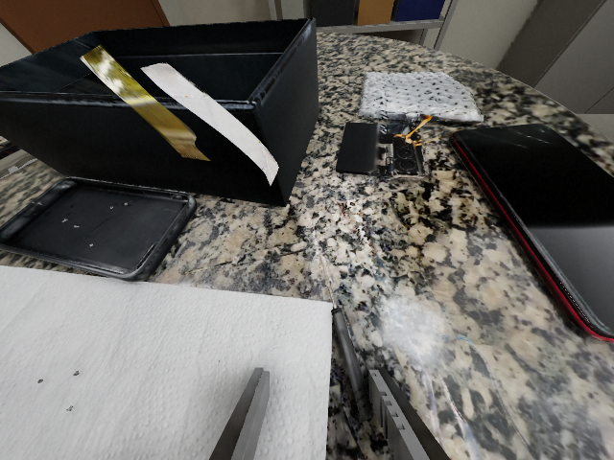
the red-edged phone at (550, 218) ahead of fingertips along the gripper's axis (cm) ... 2.4
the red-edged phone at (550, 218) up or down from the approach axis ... up
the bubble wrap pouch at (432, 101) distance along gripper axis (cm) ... 8.5
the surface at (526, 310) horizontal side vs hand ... right
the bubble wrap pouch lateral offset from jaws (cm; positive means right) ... +12.0
